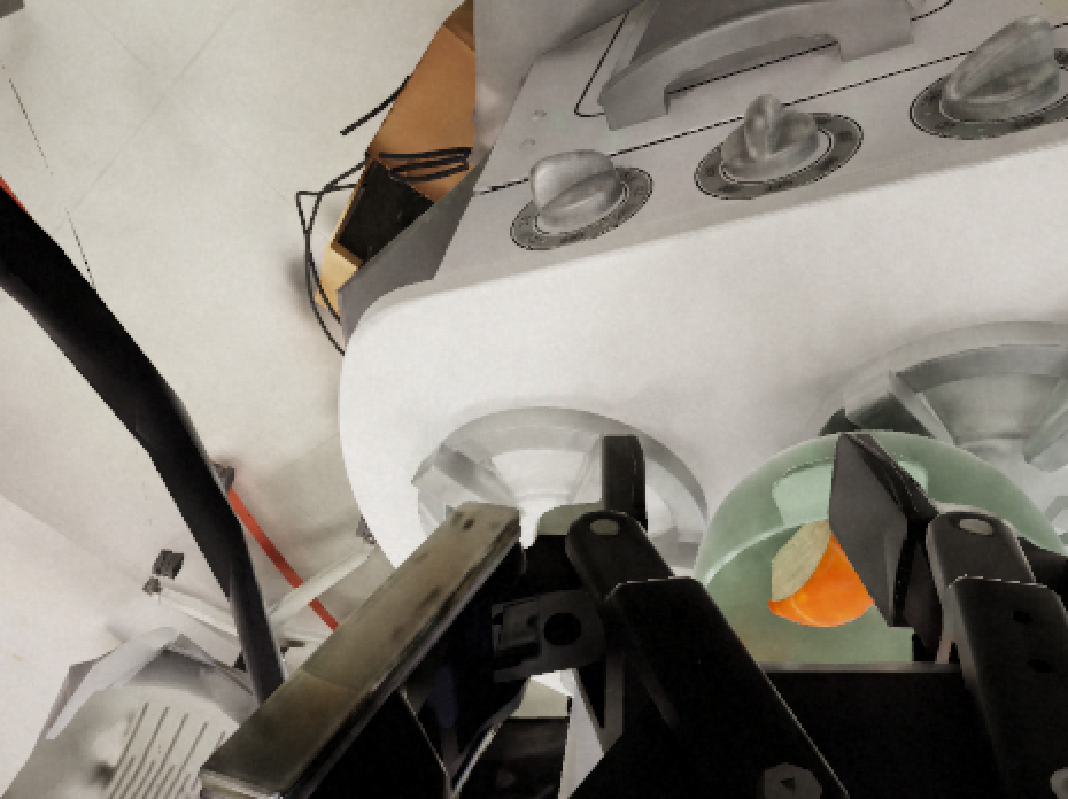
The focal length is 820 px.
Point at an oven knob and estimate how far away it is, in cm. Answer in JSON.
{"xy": [1025, 79], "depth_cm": 25.4}
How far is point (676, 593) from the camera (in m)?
0.101
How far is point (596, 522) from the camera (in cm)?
12.6
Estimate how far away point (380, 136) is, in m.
0.774
